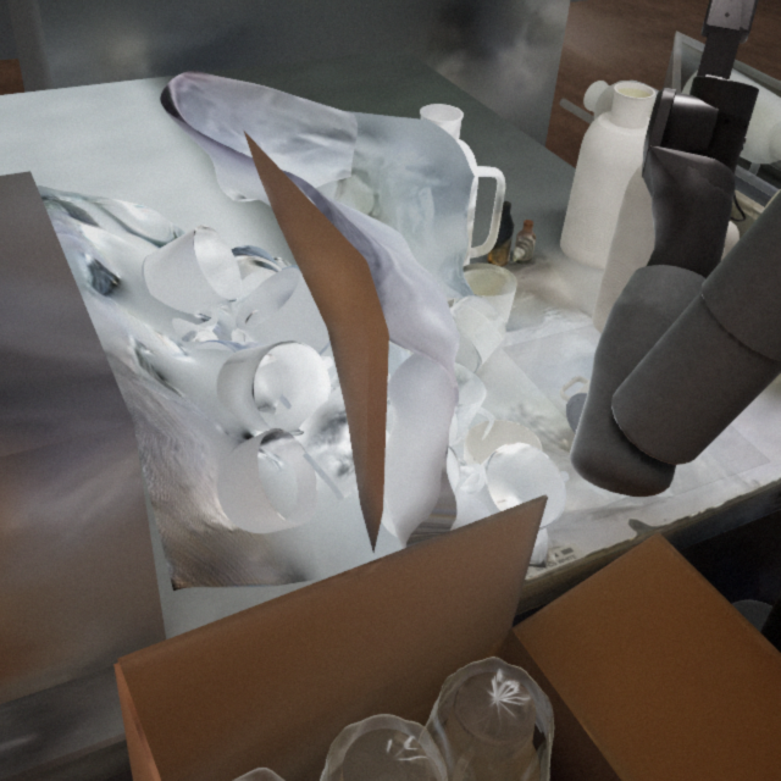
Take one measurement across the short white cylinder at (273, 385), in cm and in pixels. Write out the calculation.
Real size ≈ 11.2 cm
Edges: (216, 377), (330, 393)
Apparent size = sqrt((330 - 216)^2 + (393 - 377)^2) = 115 px
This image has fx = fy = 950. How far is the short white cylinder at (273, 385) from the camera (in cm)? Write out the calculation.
Depth = focal length * real size / apparent size = 950 * 11.2 / 115 = 92.5 cm
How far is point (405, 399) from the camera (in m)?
0.835
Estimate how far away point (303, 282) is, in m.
1.012
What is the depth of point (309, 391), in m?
0.947
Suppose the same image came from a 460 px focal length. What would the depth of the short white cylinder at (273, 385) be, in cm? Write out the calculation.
Depth = focal length * real size / apparent size = 460 * 11.2 / 115 = 44.8 cm
